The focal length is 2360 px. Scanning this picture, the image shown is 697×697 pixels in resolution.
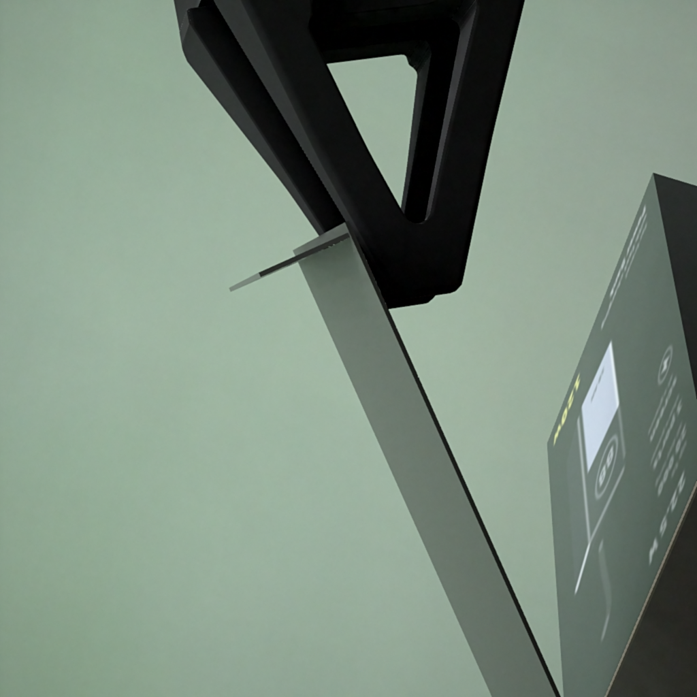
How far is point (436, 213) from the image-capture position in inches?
19.40

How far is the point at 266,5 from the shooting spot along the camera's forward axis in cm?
48.0

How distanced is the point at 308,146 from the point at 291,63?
0.02 m

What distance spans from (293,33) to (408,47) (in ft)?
0.16

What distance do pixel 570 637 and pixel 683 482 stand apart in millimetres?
88

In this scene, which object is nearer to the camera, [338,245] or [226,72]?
[338,245]

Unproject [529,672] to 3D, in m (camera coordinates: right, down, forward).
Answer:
(0.036, 0.065, 0.474)

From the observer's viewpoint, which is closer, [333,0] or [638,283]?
[333,0]

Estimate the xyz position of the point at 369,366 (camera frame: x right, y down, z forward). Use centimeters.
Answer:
(0.5, 0.4, 50.4)

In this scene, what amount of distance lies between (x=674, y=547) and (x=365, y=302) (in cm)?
13.2

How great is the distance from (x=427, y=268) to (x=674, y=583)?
122mm

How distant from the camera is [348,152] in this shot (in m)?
0.49

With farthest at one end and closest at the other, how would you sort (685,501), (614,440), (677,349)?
1. (614,440)
2. (677,349)
3. (685,501)

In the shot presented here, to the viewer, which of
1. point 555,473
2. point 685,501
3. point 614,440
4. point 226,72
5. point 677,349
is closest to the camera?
point 226,72

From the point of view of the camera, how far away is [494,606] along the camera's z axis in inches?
18.96

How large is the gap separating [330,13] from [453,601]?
0.14 meters

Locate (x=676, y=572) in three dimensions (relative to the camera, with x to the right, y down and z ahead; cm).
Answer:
(7.9, 5.4, 56.6)

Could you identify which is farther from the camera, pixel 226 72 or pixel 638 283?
pixel 638 283

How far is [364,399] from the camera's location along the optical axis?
536 mm

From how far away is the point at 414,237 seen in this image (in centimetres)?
49.2

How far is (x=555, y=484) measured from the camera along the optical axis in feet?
2.36

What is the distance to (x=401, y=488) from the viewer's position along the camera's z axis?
54.2 centimetres

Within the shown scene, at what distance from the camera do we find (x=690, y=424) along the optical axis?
0.58 metres
